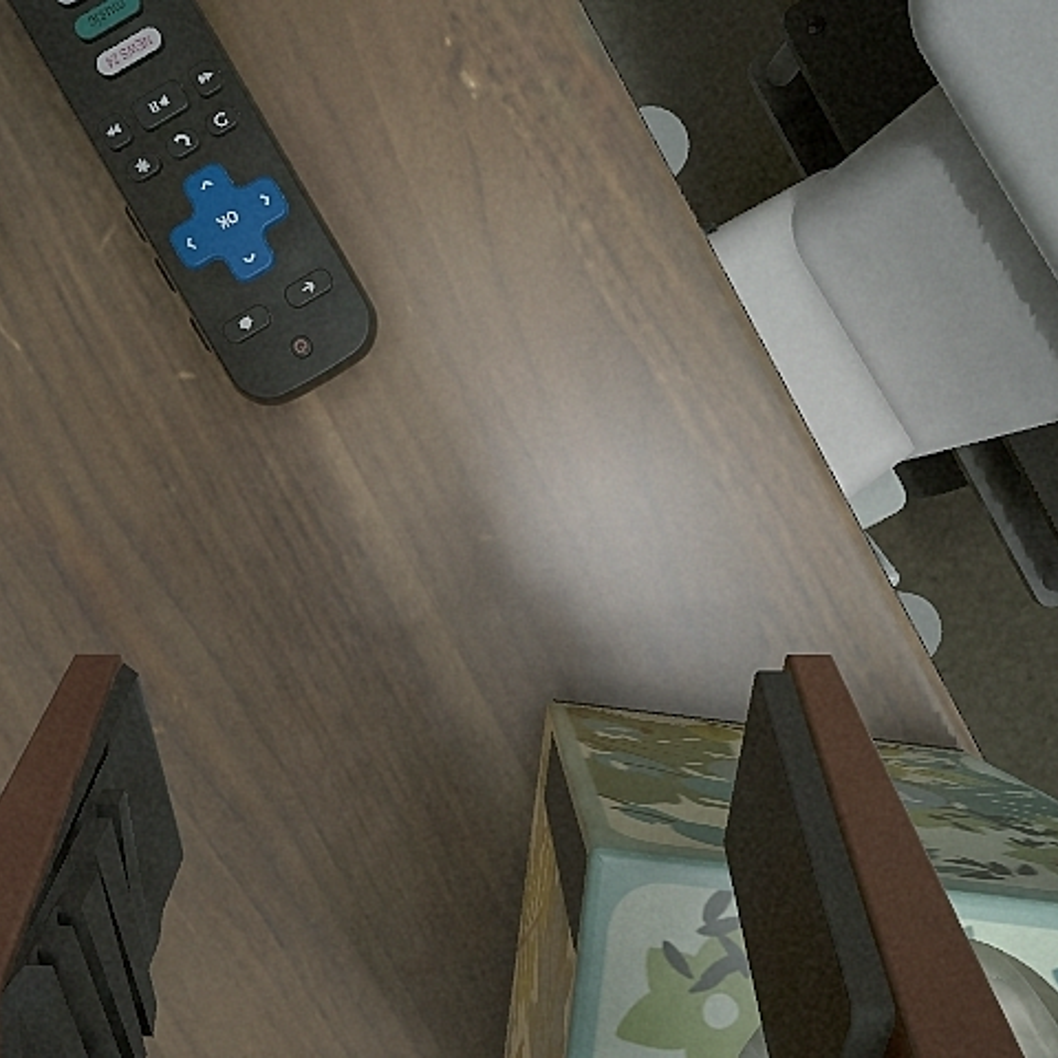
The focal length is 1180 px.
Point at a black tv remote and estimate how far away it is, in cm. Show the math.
Pixel: (135, 98)
Edge pixels: (126, 215), (273, 130)
Span in pixels = √((273 − 126)² + (215 − 130)²) = 170 px
Actual span ≈ 4.2 cm
Depth = focal length × actual span / span in pixels = 1180 × 4.2 / 170 = 29.2 cm
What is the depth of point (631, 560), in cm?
30.9
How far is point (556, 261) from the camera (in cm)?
30.6
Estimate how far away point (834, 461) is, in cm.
74.8
